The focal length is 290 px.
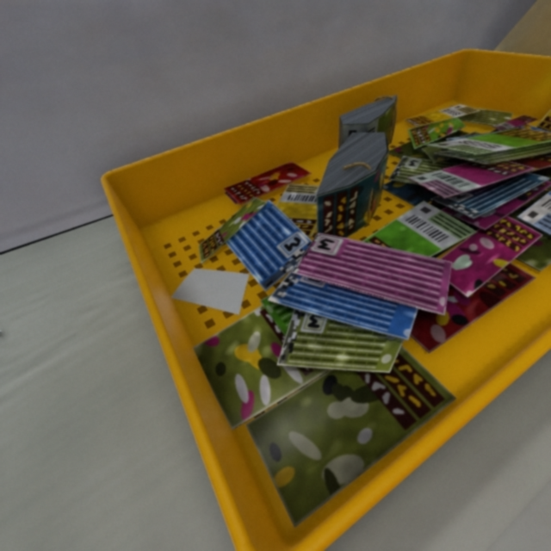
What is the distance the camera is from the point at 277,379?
8.5 centimetres

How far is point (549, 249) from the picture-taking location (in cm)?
10.6

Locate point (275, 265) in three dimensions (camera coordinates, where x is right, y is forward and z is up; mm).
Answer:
(0, 116, 4)

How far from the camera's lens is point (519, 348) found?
0.276 ft

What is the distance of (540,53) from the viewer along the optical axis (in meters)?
0.21

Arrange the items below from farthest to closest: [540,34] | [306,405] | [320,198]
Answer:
[540,34]
[320,198]
[306,405]

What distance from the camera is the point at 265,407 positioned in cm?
8.0

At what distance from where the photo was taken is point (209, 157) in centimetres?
14.6

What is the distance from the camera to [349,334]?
3.46 inches

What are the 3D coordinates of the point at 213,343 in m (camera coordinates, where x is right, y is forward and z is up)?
(-0.021, 0.096, -0.022)

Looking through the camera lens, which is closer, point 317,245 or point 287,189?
point 317,245

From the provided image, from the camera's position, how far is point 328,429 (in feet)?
0.24

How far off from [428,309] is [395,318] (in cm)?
1.0

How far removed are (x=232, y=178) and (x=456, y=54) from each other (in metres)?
0.17

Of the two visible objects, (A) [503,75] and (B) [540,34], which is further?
(B) [540,34]

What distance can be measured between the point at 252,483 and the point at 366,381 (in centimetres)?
3.8

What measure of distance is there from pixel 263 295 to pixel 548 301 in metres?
0.09
